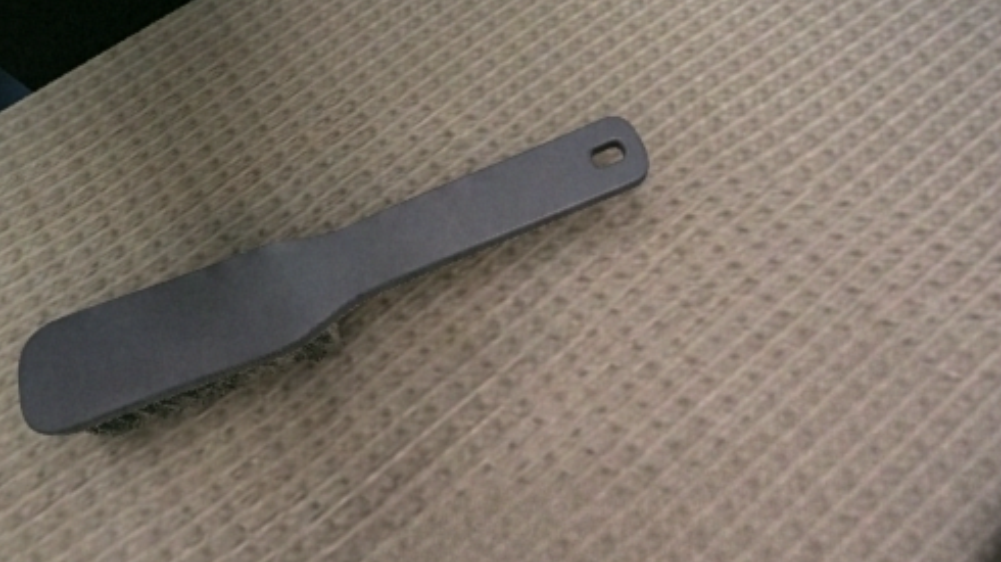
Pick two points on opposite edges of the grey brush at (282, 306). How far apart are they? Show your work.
Real span: about 20.5 cm
Edges: (20, 403), (647, 173)
Apparent span = sqrt((647 - 20)^2 + (403 - 173)^2) = 668 px
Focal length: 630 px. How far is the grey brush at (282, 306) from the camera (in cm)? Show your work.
Depth = focal length * real span / apparent span = 630 * 20.5 / 668 = 19.3 cm
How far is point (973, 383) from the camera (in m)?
0.205
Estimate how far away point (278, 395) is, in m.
0.219
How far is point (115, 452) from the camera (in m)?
0.216
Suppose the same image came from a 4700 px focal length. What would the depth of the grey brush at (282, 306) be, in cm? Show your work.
Depth = focal length * real span / apparent span = 4700 * 20.5 / 668 = 144.2 cm
